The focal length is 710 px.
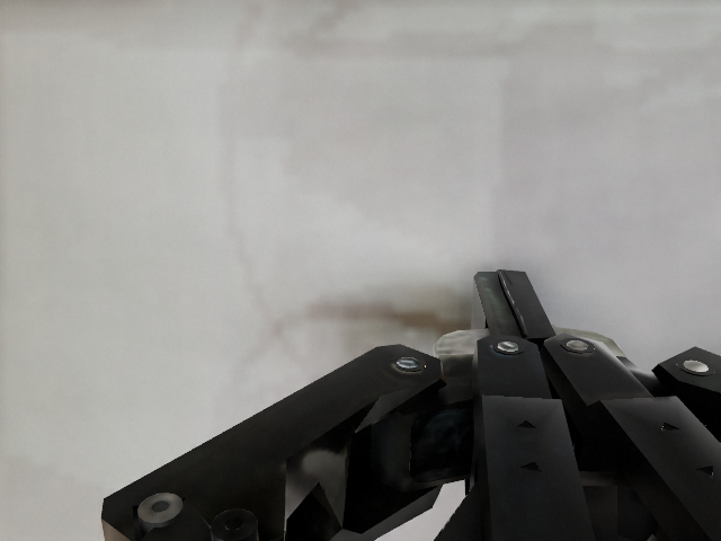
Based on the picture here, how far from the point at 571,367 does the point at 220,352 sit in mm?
131

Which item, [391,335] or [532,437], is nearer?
[532,437]

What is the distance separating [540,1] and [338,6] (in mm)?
50

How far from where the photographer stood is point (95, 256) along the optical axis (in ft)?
0.781

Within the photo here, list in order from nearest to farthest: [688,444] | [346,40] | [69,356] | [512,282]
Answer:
[688,444], [512,282], [346,40], [69,356]

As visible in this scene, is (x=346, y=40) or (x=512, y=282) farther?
(x=346, y=40)

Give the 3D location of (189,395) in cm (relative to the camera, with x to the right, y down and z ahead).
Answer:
(-5.6, 4.1, 23.1)

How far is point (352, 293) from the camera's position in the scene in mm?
192

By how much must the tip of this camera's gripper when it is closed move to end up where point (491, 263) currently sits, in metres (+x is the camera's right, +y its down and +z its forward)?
(0.000, -0.011, 0.002)

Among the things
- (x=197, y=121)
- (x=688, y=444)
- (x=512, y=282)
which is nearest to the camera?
(x=688, y=444)

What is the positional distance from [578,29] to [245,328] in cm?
12.3

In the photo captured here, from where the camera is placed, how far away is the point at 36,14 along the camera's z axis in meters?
0.226

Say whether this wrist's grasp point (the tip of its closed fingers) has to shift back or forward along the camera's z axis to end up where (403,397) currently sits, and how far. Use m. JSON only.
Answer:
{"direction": "back", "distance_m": 0.059}

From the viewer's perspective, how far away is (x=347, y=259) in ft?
0.626

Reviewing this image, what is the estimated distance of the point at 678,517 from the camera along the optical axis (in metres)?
0.081

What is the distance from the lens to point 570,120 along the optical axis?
155mm

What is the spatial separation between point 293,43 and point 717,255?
0.371 ft

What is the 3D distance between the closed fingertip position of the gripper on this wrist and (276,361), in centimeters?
7.3

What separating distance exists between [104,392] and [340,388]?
0.169 metres

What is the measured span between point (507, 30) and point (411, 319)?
74 millimetres

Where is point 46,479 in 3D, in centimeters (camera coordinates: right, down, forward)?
(-12.4, 8.3, 28.0)

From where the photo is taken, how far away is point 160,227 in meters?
0.221

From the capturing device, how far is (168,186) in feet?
0.707

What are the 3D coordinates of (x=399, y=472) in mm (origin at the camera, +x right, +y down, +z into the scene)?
(7, 34, 119)

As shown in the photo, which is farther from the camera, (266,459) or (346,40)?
(346,40)

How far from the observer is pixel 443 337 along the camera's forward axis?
0.138 meters

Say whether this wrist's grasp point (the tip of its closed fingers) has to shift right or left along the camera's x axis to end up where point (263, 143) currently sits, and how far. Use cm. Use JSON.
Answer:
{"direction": "left", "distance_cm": 5.9}
